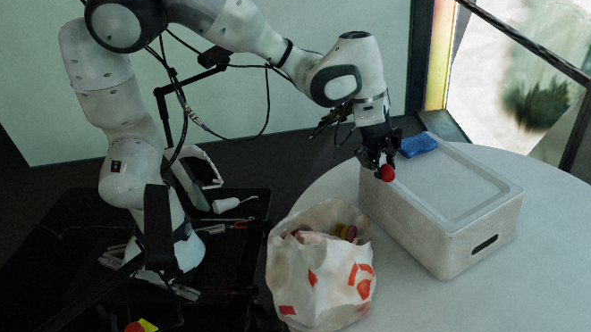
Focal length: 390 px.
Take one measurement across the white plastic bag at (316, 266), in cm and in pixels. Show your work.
Actual span ≈ 25.7 cm
Edge pixels: (265, 270), (371, 263)
Apparent span = √((371 − 265)² + (270 − 263)²) = 106 px
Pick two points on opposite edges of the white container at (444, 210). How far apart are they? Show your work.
Actual span ≈ 31.6 cm
Edge pixels: (398, 242), (475, 159)
Apparent span = √((475 − 398)² + (242 − 159)²) = 113 px
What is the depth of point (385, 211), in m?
1.091
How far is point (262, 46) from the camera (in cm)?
81.4
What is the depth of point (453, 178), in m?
1.050
